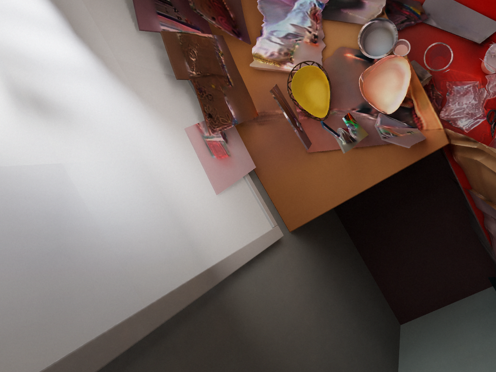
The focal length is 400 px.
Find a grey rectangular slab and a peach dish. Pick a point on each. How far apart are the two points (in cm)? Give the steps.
Grey rectangular slab: at (458, 13), depth ~ 142.5 cm
Peach dish: at (390, 83), depth ~ 139.9 cm
Difference across the image ~ 35.4 cm
Depth difference = 142.5 - 139.9 = 2.6 cm
Straight-line distance = sqrt(difference across the image**2 + depth difference**2) = sqrt(35.4**2 + 2.6**2) = 35.5 cm
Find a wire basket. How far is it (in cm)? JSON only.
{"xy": [313, 85], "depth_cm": 145.0}
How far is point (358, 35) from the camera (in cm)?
136.0
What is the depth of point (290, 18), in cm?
141.3
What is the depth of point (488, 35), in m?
1.41
